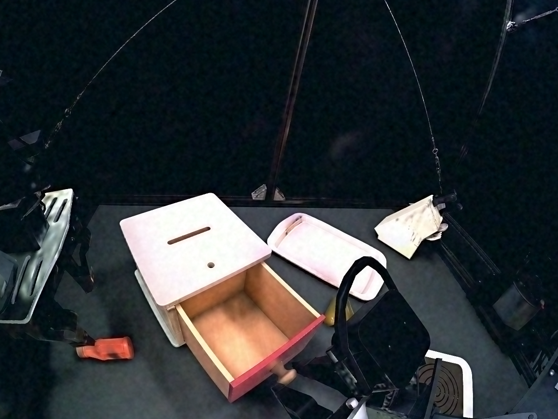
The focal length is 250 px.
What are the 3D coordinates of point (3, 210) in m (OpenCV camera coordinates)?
(-0.188, 0.001, 0.092)

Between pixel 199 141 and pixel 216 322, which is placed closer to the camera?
pixel 216 322

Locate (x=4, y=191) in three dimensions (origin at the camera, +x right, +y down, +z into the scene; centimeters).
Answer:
(-16.3, -1.1, 8.0)

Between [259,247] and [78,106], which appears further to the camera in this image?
[78,106]

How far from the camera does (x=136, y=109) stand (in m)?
0.380

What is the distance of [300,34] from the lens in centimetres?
34.8

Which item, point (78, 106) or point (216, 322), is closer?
point (216, 322)

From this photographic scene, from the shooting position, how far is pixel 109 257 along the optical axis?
1.146ft

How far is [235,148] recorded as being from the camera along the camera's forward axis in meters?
0.482

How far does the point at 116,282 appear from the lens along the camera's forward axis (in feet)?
1.040

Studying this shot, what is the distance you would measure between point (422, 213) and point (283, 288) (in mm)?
343

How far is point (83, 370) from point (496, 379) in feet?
2.183

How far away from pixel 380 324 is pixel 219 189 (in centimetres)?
47.4

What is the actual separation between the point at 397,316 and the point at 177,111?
1.484 feet

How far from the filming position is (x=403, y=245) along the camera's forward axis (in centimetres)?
49.1

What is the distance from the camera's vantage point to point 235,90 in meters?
0.411

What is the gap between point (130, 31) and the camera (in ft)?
0.950
